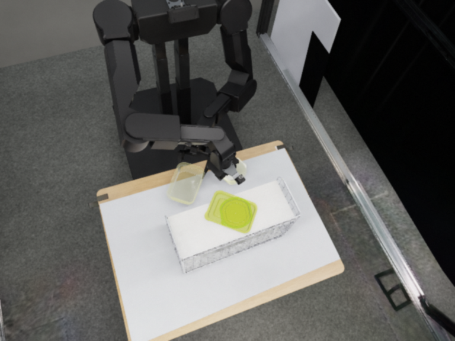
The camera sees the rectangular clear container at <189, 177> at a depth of 135 centimetres.
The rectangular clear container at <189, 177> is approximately 11 centimetres in width.
